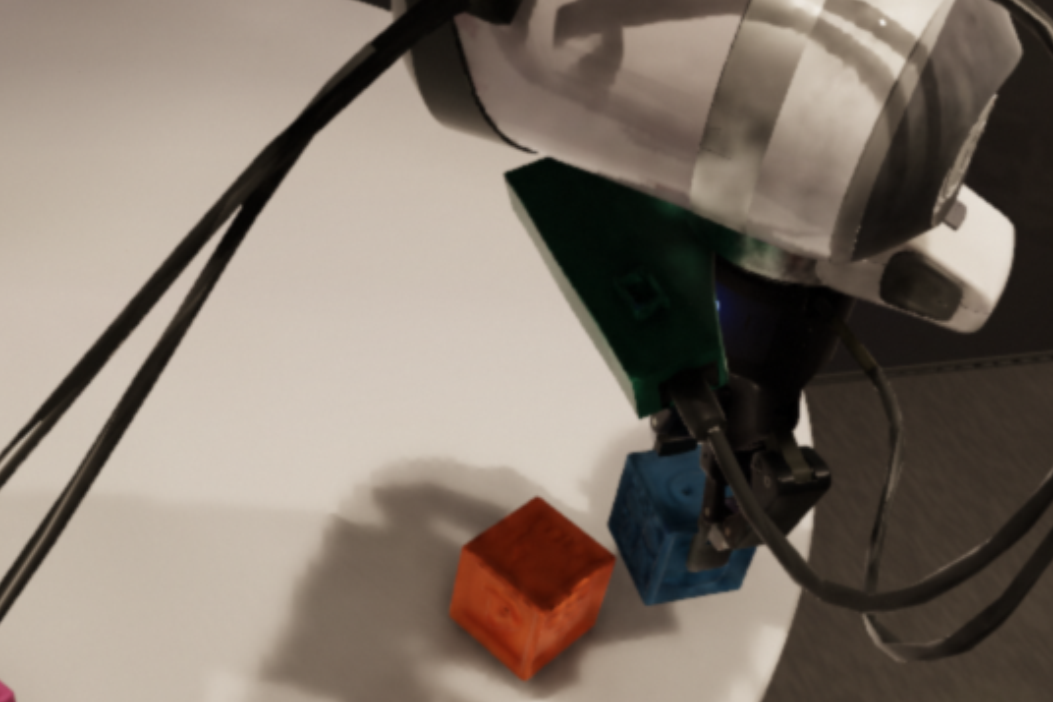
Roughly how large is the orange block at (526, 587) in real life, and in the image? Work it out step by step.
Real size ~ 7.4 cm
Endpoints: (479, 641), (579, 528)
Size in the image = sqrt((579 - 479)**2 + (641 - 528)**2) = 151 px
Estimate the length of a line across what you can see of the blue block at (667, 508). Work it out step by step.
Real size ~ 8.0 cm
Endpoints: (641, 452), (708, 595)
Size in the image = sqrt((708 - 641)**2 + (595 - 452)**2) = 158 px
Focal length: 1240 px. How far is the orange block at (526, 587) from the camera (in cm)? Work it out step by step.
Distance from the camera = focal length * real size / size in the image = 1240 * 7.4 / 151 = 60.8 cm
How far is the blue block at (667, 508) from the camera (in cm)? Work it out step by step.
Distance from the camera = focal length * real size / size in the image = 1240 * 8.0 / 158 = 62.8 cm
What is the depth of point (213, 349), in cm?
73.0
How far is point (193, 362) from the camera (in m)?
0.718
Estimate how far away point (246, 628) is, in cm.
58.7
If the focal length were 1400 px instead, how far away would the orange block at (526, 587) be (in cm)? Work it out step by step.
Distance from the camera = focal length * real size / size in the image = 1400 * 7.4 / 151 = 68.6 cm
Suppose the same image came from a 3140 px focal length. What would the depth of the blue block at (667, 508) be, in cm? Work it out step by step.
Distance from the camera = focal length * real size / size in the image = 3140 * 8.0 / 158 = 159.0 cm
